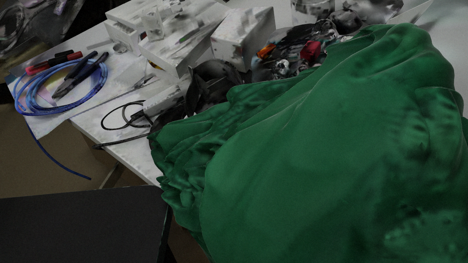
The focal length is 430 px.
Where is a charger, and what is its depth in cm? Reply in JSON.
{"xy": [170, 100], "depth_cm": 90.7}
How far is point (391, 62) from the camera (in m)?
0.509
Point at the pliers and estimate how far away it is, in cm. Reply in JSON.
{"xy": [70, 82], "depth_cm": 103.7}
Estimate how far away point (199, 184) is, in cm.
60.7
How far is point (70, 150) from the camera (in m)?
1.980
